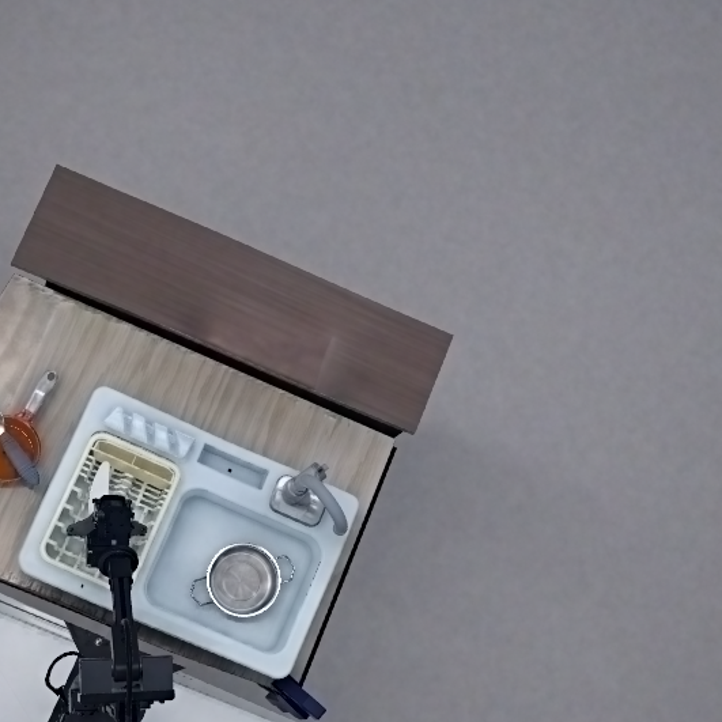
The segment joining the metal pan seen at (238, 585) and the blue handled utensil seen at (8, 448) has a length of 36cm.
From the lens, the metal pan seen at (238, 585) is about 242cm away.
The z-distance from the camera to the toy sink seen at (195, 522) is 242cm.
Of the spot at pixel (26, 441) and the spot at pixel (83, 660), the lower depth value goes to the spot at pixel (83, 660).
